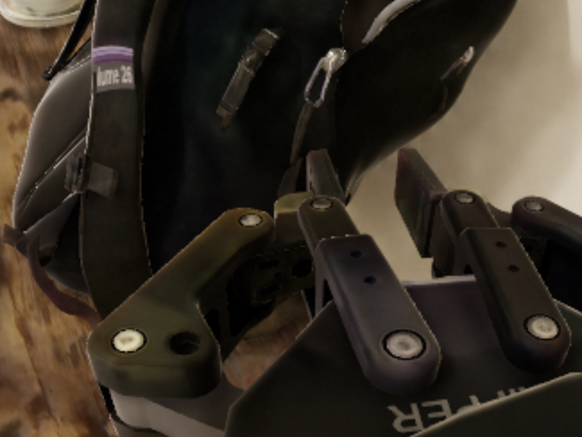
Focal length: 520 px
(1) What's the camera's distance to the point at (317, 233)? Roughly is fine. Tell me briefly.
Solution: Around 0.12 m.
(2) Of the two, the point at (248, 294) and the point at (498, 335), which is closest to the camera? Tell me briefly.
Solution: The point at (498, 335), it seems.
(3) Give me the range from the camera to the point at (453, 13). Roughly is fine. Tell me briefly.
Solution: Roughly 0.22 m from the viewpoint.
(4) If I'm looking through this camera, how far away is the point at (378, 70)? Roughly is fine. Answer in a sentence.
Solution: That's 0.25 m.
